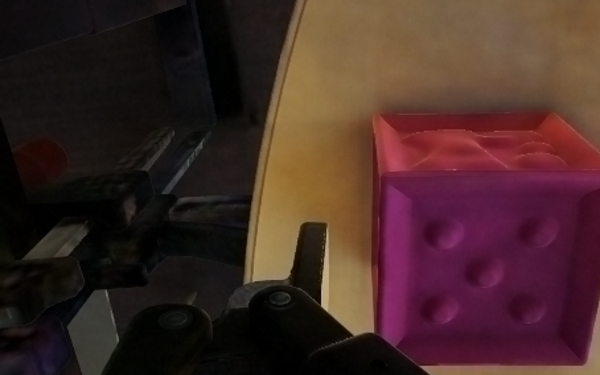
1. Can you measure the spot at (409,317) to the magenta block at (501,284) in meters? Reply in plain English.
Straight line: 0.025 m.
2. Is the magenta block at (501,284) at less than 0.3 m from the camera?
yes
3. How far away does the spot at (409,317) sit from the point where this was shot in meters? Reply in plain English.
Its depth is about 0.161 m.
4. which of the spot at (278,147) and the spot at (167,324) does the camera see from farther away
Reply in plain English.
The spot at (278,147) is further.
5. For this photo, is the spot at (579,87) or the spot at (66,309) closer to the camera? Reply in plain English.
Looks like the spot at (579,87).
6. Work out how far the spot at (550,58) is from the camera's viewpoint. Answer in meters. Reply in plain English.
It's roughly 0.185 m from the lens.
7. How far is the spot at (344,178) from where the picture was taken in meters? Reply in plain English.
It's roughly 0.204 m from the lens.
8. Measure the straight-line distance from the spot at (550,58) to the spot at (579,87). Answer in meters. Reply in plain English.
It comes to 0.013 m.
